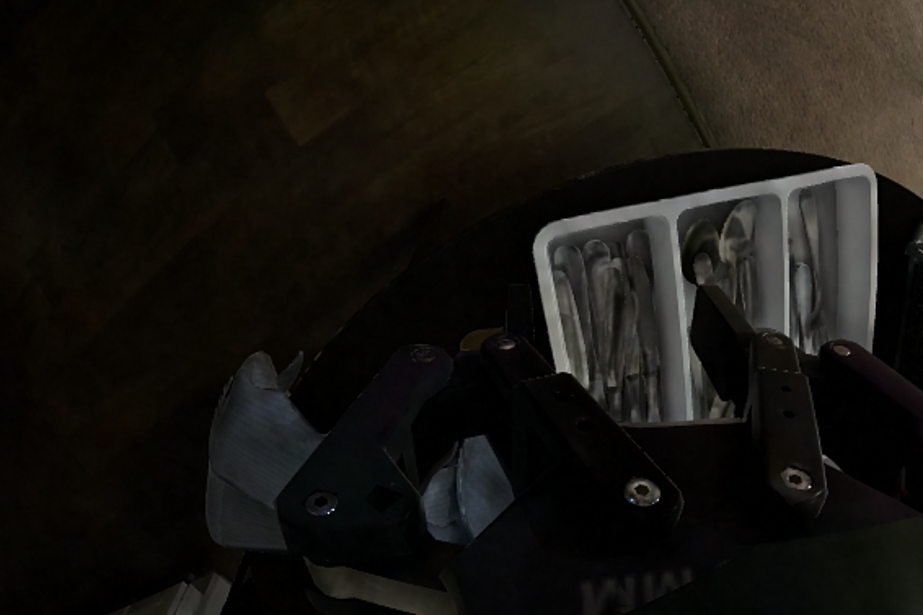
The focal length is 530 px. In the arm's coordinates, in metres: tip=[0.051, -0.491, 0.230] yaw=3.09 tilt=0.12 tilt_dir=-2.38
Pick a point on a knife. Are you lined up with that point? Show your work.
Knife: pixel (591, 258)
Where the gripper would land: (531, 202)
Error right in the image: about 0.044 m
Error up in the image: about -0.042 m
Image right, in the arm's axes = (cos(yaw), sin(yaw)) = (cos(3.09), sin(3.09)) = (-0.999, 0.052)
Image up, in the arm's axes = (-sin(yaw), cos(yaw)) = (-0.052, -0.999)
Move = error right * image right + error up * image up = 0.044 * (-0.999, 0.052) + (-0.042) * (-0.052, -0.999) = (-0.042, 0.044) m
New position = tip + move = (0.051, -0.491) + (-0.042, 0.044) = (0.009, -0.447) m
Length of the move = sqrt((-0.042)^2 + 0.044^2) = 0.061 m
Lined up (within 0.02 m)? 0.061 >= 0.02, so no
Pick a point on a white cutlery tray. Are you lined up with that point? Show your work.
White cutlery tray: pixel (845, 185)
Where the gripper would land: (531, 202)
Error right in the image: about 0.269 m
Error up in the image: about 0.025 m
Image right, in the arm's axes = (cos(yaw), sin(yaw)) = (cos(3.09), sin(3.09)) = (-0.999, 0.052)
Image up, in the arm's axes = (-sin(yaw), cos(yaw)) = (-0.052, -0.999)
Move = error right * image right + error up * image up = 0.269 * (-0.999, 0.052) + 0.025 * (-0.052, -0.999) = (-0.270, -0.011) m
New position = tip + move = (0.051, -0.491) + (-0.270, -0.011) = (-0.219, -0.502) m
Length of the move = sqrt((-0.270)^2 + (-0.011)^2) = 0.270 m
Lined up (within 0.02 m)? 0.270 >= 0.02, so no
